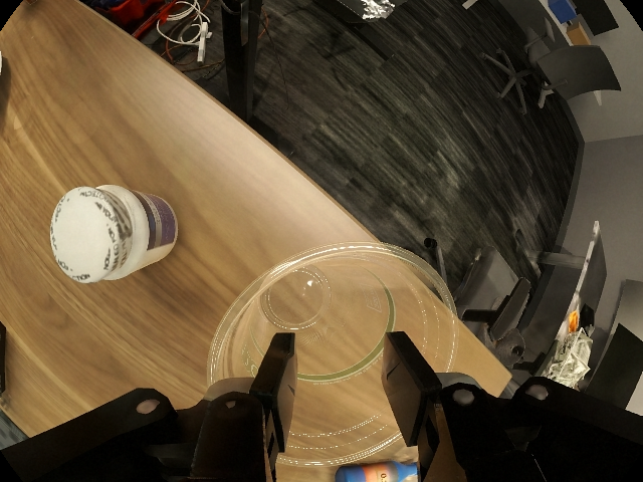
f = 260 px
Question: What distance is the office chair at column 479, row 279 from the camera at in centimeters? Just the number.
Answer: 96

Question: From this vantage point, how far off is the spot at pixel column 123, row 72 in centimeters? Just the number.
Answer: 14

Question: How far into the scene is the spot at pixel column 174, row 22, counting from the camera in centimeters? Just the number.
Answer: 97

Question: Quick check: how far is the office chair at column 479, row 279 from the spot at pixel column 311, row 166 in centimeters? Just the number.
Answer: 93

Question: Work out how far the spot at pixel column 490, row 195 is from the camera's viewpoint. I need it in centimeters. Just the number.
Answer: 161

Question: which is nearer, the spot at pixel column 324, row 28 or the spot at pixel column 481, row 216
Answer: spot at pixel column 324, row 28

